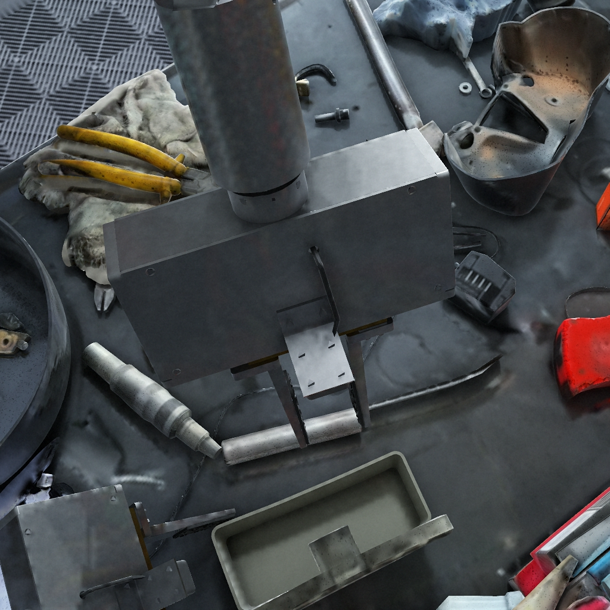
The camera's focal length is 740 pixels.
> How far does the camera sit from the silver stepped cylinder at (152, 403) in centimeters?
About 65.1 centimetres.
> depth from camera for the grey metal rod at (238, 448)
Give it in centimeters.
It's 64.2 centimetres away.
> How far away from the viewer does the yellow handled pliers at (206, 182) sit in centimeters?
Maybe 72.7 centimetres.
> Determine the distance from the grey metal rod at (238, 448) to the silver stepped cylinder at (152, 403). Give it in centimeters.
approx 8.6 centimetres
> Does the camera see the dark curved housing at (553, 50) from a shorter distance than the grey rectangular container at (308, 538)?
no
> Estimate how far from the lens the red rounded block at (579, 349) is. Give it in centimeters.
Maybe 64.8 centimetres.
